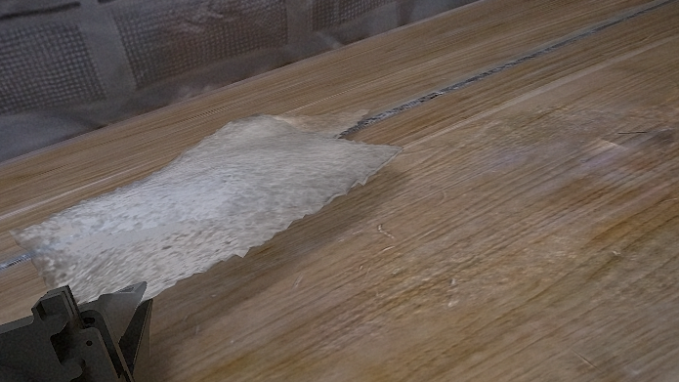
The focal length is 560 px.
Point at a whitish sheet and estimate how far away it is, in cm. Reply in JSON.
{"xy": [167, 241], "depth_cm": 36.7}
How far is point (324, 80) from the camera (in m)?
0.695
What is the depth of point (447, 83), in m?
0.601
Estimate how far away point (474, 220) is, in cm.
37.7
